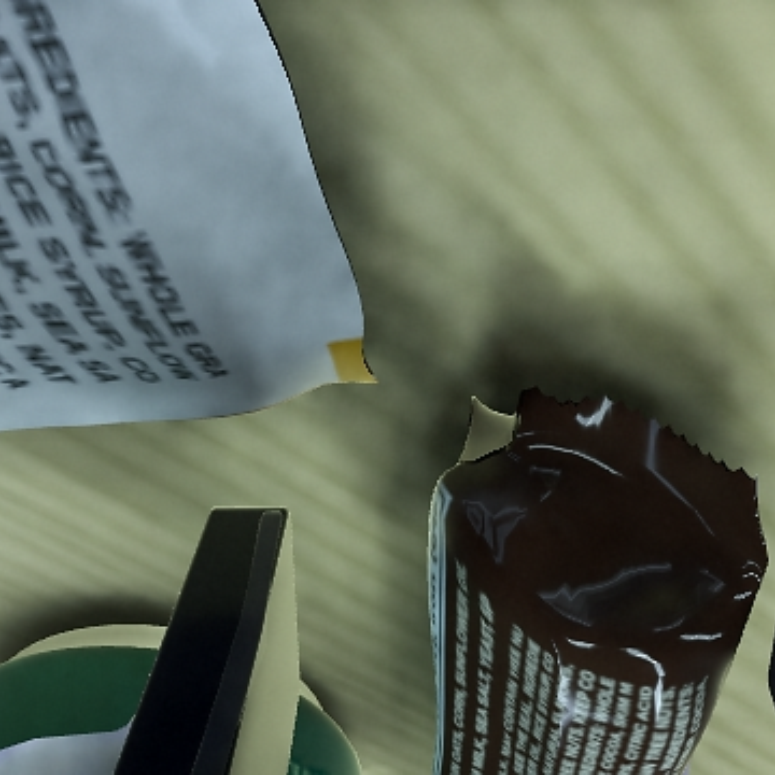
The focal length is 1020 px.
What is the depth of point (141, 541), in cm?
11.9
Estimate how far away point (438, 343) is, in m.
0.098
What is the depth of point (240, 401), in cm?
8.3
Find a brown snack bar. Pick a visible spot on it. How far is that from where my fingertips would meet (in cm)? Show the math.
Where the fingertips would meet: at (532, 586), depth: about 9.9 cm
Brown snack bar: at (627, 550), depth: about 9.2 cm
Forward = object depth - fingertip depth = 9.2 - 9.9 = -0.7 cm
Right of the fingertips: about 0.8 cm
Down from the fingertips: about -0.5 cm
Distance = sqrt(forward^2 + right^2 + down^2) = sqrt((-0.7)^2 + 0.8^2 + (-0.5)^2) = 1.2 cm
